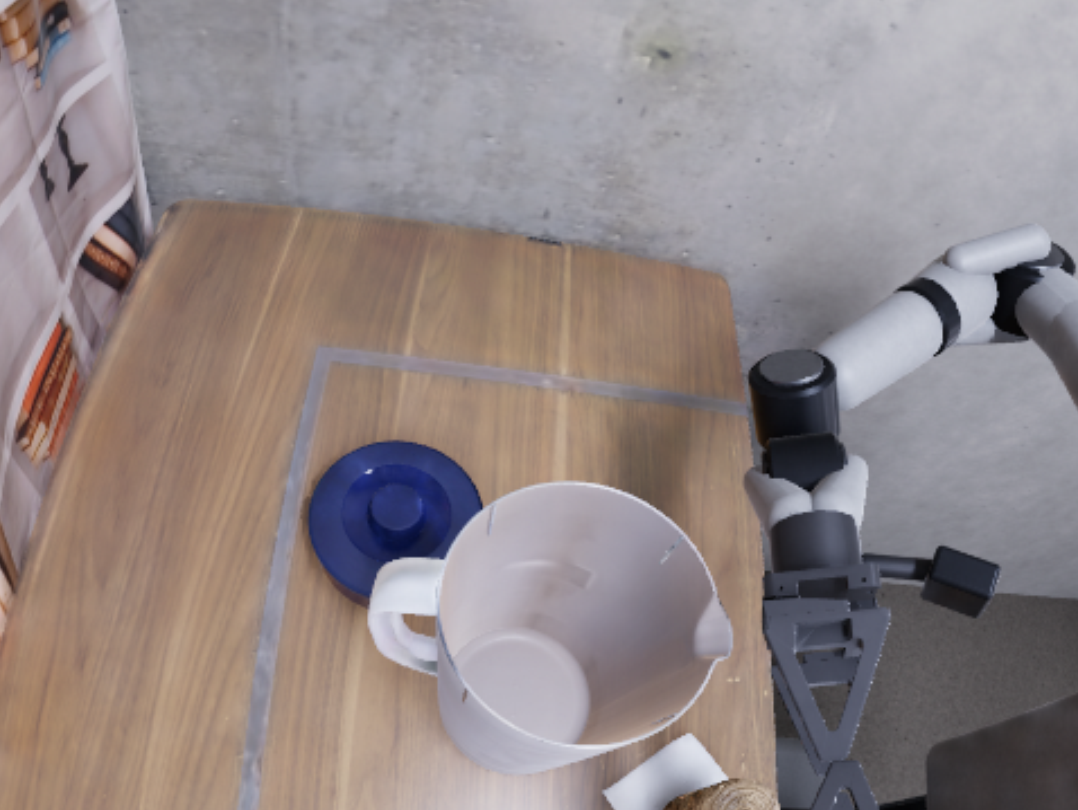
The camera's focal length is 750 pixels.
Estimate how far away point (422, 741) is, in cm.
60.9
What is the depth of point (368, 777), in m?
0.585
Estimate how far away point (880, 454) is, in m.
1.293
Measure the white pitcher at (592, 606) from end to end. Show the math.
Real span ~ 19.2 cm
Opposite edges: (437, 697), (694, 547)
Apparent span = sqrt((694 - 437)**2 + (697 - 547)**2) = 298 px
